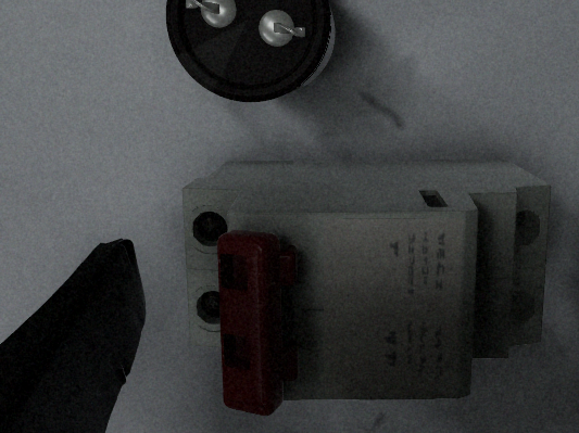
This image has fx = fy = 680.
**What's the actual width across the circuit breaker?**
7 centimetres

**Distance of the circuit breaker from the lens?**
11 centimetres

